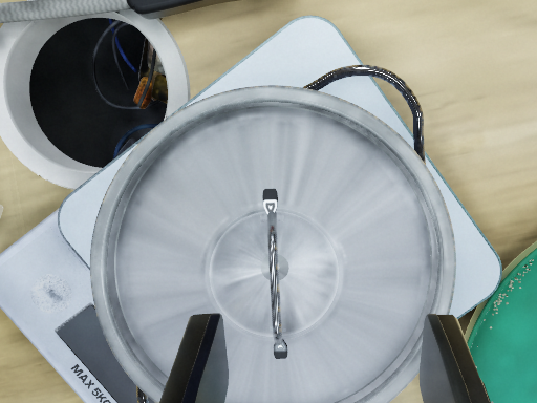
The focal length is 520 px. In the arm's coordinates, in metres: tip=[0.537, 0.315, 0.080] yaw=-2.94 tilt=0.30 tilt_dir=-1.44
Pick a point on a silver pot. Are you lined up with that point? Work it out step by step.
Silver pot: at (371, 72)
Going straight down, the gripper lands at: (318, 284)
Gap right in the picture ~ 0.019 m
Gap up in the picture ~ 0.071 m
Picture right, in the arm's axes = (cos(yaw), sin(yaw)) = (cos(-2.94), sin(-2.94)) = (-0.980, -0.200)
Picture up, in the arm's axes = (-sin(yaw), cos(yaw)) = (0.200, -0.980)
Move = gap right * picture right + gap up * picture up = 0.019 * (-0.980, -0.200) + 0.071 * (0.200, -0.980) = (-0.004, -0.073) m
Target = tip + move = (0.537, 0.315) + (-0.004, -0.073) = (0.533, 0.242) m
Length of the move = sqrt((-0.004)**2 + (-0.073)**2) = 0.073 m
Lined up (within 0.02 m)? 0.073 >= 0.02, so no
